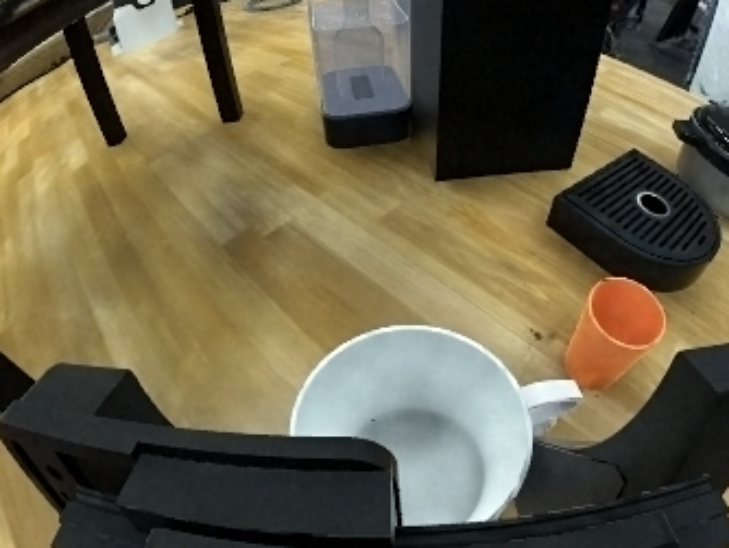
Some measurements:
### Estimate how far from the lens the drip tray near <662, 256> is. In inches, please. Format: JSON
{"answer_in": 8.2}

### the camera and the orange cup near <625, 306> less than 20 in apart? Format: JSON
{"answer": true}

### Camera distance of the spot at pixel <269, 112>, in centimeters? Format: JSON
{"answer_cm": 42.1}

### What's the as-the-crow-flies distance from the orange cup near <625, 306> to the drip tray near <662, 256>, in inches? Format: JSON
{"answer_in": 2.5}

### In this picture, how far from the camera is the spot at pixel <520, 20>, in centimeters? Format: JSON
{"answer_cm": 21.4}

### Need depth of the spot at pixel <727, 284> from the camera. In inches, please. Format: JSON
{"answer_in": 8.7}

